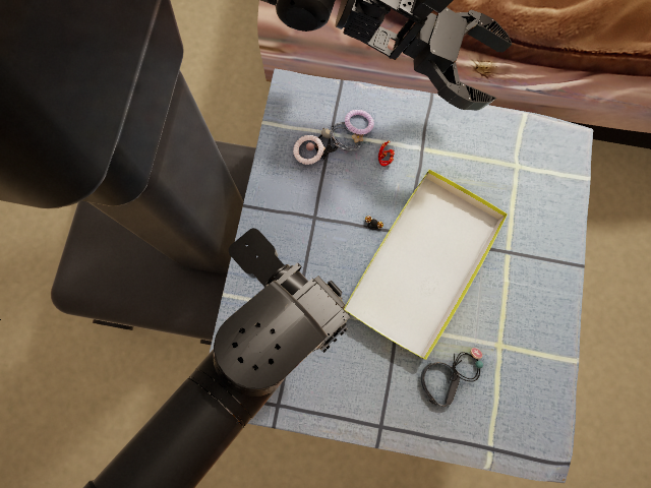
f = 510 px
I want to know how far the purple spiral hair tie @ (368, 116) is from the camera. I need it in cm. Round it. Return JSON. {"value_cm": 93}
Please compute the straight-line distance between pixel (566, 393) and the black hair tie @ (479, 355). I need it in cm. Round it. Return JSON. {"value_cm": 15}
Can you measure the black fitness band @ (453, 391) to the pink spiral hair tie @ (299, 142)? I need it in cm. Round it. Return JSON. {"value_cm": 50}
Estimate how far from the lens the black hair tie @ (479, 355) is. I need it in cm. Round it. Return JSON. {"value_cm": 83}
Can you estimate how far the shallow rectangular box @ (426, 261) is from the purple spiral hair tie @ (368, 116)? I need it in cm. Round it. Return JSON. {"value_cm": 29}
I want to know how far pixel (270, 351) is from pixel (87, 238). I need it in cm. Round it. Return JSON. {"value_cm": 86}
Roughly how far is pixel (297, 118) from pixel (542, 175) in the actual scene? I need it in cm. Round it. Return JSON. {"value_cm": 46}
